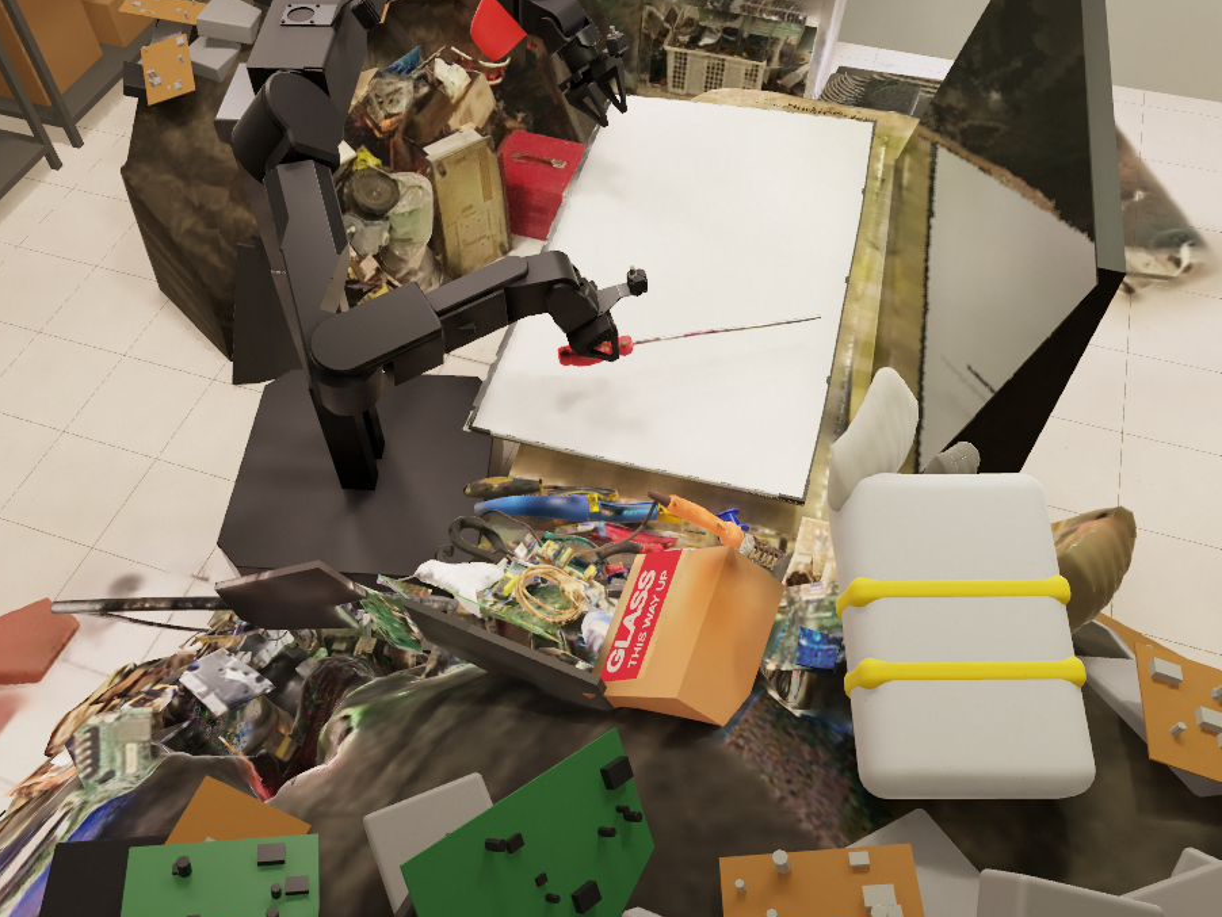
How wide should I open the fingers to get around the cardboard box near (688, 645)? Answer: approximately 0.164 m
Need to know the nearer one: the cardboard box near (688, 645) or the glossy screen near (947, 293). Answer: the cardboard box
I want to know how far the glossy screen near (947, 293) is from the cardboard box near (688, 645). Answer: approximately 0.725 m
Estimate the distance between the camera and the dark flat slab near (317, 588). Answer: approximately 1.186 m
